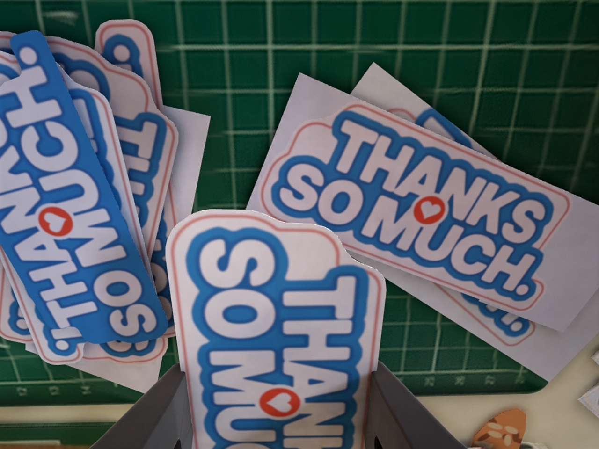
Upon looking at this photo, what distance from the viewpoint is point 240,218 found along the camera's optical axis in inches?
3.25

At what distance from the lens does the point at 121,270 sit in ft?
0.44

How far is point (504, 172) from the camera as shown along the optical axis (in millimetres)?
130

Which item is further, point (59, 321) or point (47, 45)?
point (59, 321)

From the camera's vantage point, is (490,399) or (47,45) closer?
(47,45)

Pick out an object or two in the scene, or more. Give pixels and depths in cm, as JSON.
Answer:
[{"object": "blue edged sticker", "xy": [83, 263], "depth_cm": 13.3}]

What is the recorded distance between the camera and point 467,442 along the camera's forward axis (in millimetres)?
186

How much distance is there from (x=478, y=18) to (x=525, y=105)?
25 millimetres

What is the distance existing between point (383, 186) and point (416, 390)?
7.7 centimetres

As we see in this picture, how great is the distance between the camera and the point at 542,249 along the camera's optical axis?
0.14 m

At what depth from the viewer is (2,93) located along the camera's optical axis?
11.2 cm

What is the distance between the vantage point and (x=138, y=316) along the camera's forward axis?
0.464 ft

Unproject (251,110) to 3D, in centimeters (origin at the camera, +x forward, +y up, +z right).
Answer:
(12.4, 2.8, -1.2)

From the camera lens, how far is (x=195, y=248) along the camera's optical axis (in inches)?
3.36

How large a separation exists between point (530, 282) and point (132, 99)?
117 millimetres

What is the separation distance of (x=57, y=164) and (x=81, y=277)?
0.03m

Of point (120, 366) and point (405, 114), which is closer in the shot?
point (405, 114)

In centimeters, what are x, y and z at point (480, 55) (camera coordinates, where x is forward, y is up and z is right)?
(12.1, 4.0, 4.2)
